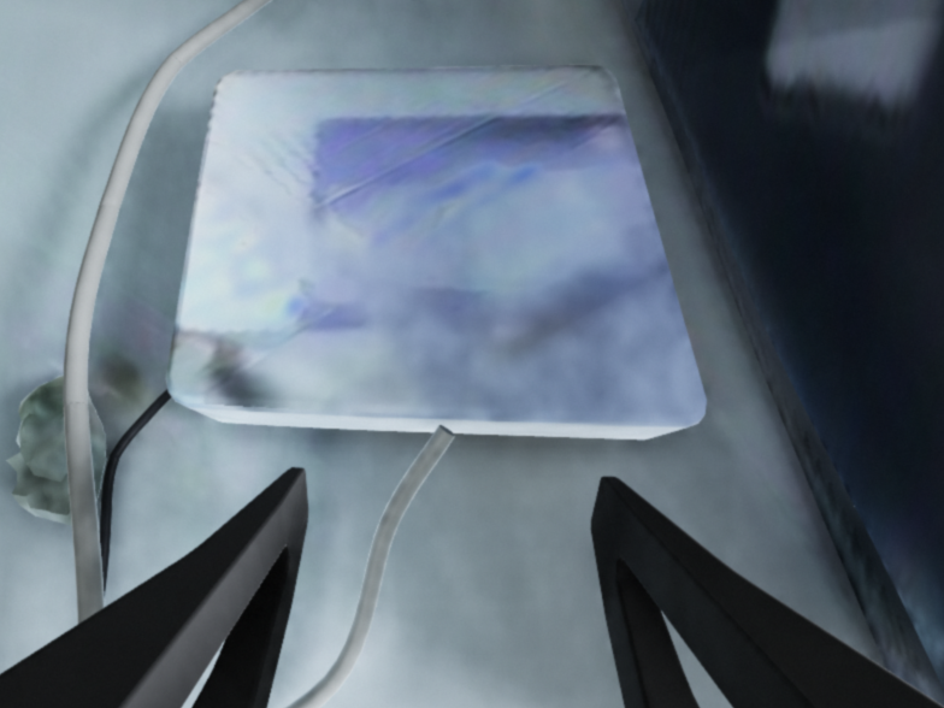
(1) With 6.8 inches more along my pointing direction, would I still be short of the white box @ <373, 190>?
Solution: No.
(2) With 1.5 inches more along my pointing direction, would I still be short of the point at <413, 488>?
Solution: No.
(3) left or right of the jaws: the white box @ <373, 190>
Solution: The answer is left.
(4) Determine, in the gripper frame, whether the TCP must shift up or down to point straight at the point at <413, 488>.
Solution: Move the gripper down.
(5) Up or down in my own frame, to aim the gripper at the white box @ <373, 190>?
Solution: The gripper should go up.
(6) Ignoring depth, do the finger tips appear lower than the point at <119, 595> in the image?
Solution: No.
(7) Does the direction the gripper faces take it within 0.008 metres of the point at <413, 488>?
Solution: No.
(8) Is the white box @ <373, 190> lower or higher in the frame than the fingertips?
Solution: In the frame, the white box @ <373, 190> appears higher than the fingertips.
